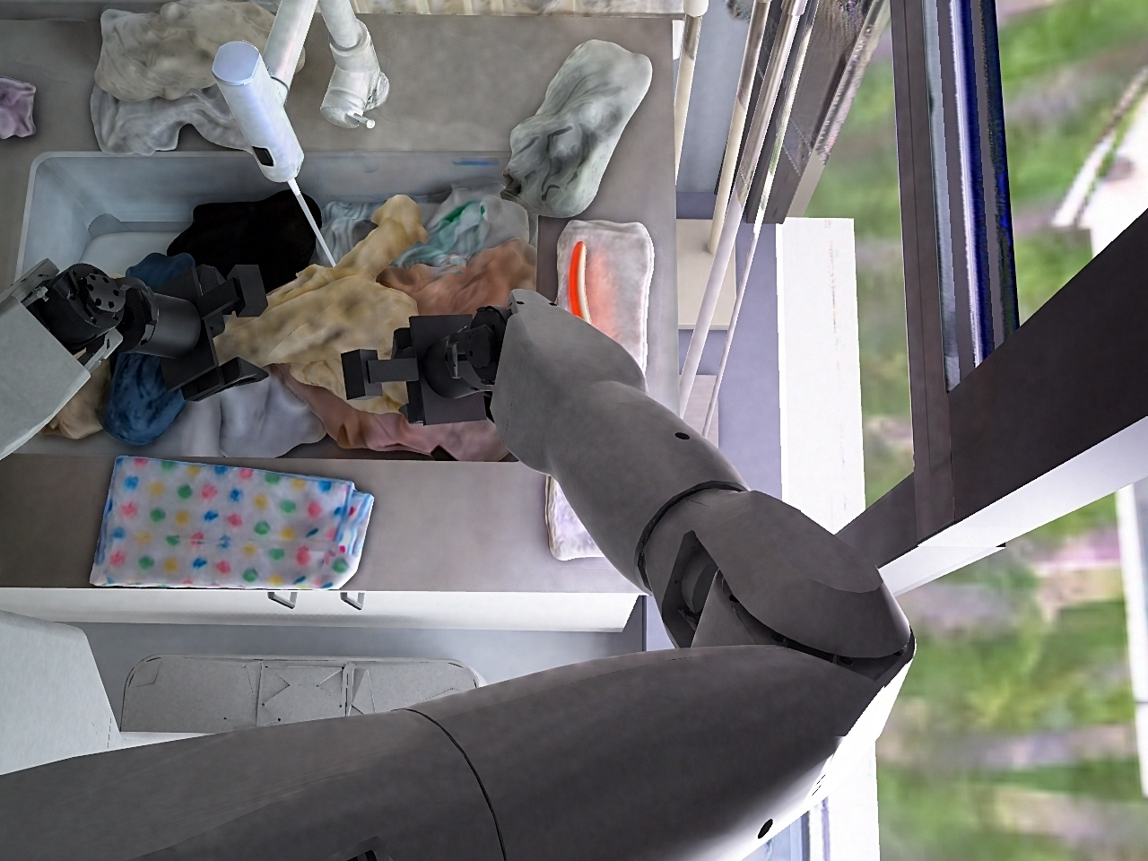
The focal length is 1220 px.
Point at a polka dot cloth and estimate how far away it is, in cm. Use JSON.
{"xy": [251, 543], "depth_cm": 112.5}
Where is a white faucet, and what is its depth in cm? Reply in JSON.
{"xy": [243, 65], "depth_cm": 91.8}
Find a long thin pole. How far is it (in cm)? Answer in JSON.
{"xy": [701, 393], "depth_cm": 189.8}
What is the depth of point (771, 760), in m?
0.54
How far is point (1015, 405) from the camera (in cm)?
74.3
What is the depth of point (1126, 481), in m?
0.71
